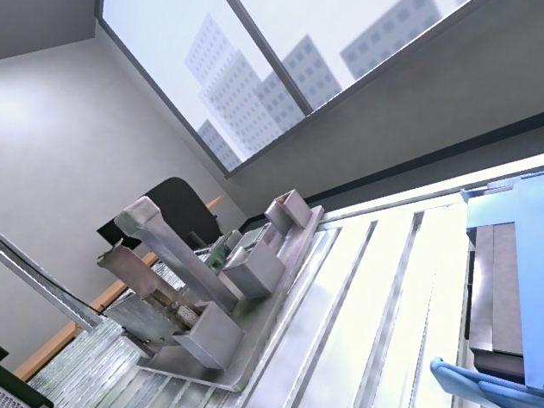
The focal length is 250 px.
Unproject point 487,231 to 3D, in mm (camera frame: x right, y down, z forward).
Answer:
(103, 13, 120)

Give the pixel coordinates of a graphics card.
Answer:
(129, 269)

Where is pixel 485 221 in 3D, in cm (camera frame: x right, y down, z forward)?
(10.7, 0.9, 12.5)

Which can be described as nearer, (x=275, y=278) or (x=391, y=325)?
(x=391, y=325)

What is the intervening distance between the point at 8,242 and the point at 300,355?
80.0cm

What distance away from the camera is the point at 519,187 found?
0.128 metres

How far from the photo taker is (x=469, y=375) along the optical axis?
0.084 metres

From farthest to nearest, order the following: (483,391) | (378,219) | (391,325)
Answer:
(378,219) > (391,325) > (483,391)

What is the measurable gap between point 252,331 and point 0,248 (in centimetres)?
76.2

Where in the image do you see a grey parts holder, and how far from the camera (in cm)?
(204, 353), 18.4 cm

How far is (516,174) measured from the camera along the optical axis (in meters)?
0.172

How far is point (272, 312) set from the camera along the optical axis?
0.682ft

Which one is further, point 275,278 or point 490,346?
point 275,278

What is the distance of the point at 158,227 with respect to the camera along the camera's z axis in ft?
0.752

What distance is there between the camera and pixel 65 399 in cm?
38.2

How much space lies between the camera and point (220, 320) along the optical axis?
19.6cm

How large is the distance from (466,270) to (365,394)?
0.284ft

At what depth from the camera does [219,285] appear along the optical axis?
0.824ft
